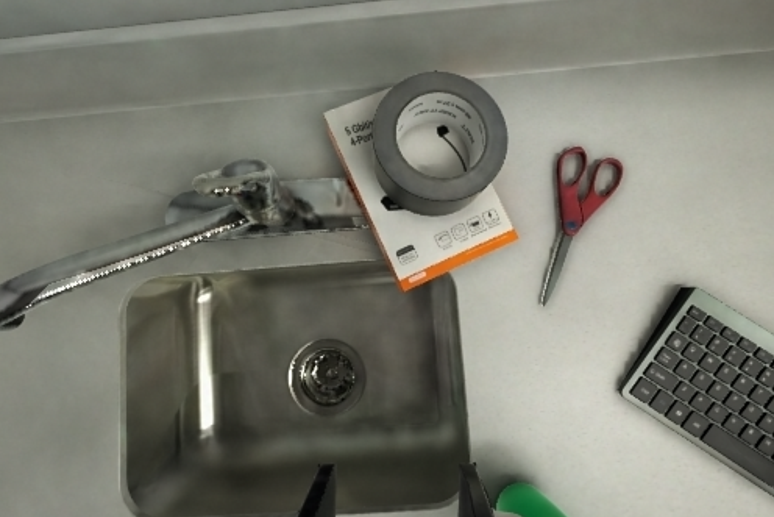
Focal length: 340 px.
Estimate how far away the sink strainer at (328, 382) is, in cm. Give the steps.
Real size ≈ 7.9 cm
Edge pixels: (328, 349), (328, 402)
Size in pixels = 402 − 349 = 53 px
Depth = focal length × real size / size in pixels = 340 × 7.9 / 53 = 50.7 cm
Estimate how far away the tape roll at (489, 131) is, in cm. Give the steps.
Real size ≈ 12.3 cm
Edge pixels: (440, 71), (440, 215)
Size in pixels = 215 − 71 = 144 px
Depth = focal length × real size / size in pixels = 340 × 12.3 / 144 = 29.0 cm
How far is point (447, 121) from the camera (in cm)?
33.8
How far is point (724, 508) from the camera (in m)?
0.350
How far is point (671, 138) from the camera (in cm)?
38.2
